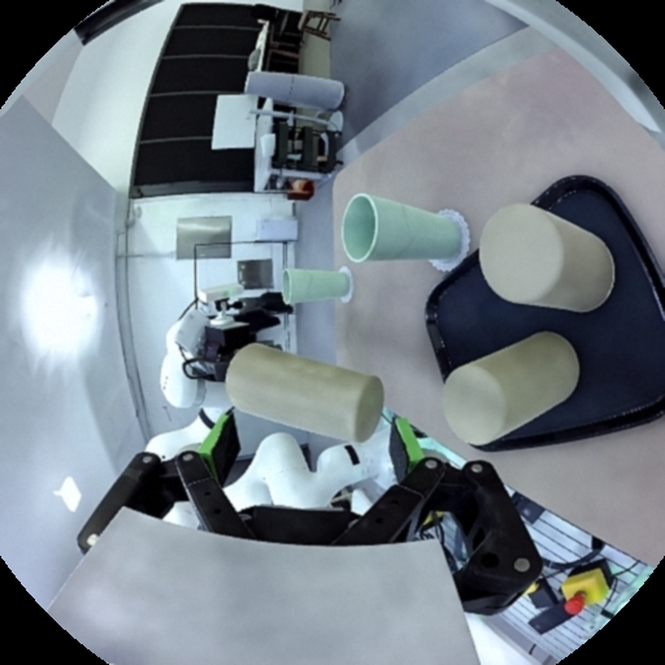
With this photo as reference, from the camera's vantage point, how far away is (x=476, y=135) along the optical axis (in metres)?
0.29

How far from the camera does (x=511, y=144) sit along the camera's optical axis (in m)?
0.25

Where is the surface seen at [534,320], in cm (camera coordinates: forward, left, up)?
(26.9, -24.2, 1.5)

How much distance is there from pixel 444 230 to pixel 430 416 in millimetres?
318

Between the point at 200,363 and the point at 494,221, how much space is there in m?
0.45

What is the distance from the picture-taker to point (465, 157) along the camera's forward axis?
1.052 feet

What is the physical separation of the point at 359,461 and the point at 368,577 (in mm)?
674

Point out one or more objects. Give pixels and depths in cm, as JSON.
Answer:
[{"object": "green cup", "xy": [326, 285], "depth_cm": 66.9}, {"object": "beige cup", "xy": [260, 390], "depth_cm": 27.0}]

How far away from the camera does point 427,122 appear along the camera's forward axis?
0.37 m

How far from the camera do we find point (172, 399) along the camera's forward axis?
45.6 cm

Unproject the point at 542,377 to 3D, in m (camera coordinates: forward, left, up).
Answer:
(0.186, -0.179, -0.038)

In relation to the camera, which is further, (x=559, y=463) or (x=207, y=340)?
(x=207, y=340)

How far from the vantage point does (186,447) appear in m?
0.11

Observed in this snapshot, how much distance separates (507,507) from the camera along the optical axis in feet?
0.22

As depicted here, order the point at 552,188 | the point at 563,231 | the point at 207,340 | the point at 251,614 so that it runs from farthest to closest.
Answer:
the point at 207,340
the point at 552,188
the point at 563,231
the point at 251,614

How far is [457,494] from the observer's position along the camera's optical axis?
0.09 meters

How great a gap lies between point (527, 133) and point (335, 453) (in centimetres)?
72.9

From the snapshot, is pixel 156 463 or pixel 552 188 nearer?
pixel 156 463
